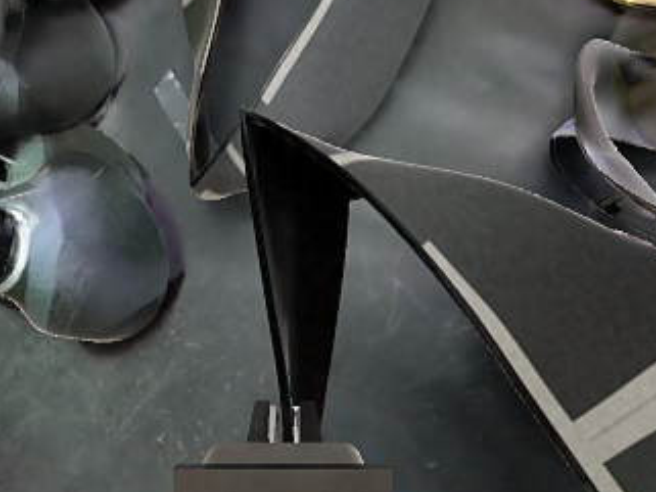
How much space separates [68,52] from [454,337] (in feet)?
0.97

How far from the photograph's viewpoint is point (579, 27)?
34.7 cm

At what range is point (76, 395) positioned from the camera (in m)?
0.34

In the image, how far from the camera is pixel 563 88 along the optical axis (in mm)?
343

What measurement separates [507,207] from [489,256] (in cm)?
1.8

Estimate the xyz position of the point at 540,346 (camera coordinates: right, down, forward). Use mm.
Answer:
(56, 28, 151)

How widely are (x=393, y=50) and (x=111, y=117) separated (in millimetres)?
183

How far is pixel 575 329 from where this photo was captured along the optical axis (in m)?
0.15

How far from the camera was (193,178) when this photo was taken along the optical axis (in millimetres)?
284

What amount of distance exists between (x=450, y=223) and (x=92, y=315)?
0.23 m

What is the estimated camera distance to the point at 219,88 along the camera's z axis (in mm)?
361

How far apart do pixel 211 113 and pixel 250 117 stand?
21.8cm

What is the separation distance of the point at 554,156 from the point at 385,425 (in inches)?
7.16

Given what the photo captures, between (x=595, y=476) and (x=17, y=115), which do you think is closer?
(x=595, y=476)

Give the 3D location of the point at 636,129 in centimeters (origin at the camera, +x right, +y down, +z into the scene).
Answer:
(16.3, -6.0, 31.9)

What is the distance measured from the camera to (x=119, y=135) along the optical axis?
1.188 ft

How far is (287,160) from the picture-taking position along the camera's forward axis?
182 millimetres

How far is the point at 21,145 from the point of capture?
36.0cm

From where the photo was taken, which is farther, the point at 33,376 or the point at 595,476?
the point at 33,376

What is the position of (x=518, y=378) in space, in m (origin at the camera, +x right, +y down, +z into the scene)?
(0.050, 0.036, 0.148)
